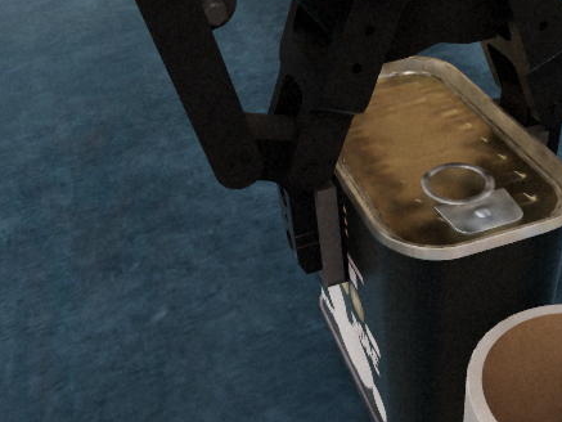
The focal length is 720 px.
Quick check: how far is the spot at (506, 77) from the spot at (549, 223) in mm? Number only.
57
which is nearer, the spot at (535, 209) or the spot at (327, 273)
spot at (535, 209)
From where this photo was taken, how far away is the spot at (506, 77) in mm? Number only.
202
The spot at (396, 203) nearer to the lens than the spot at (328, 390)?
Yes
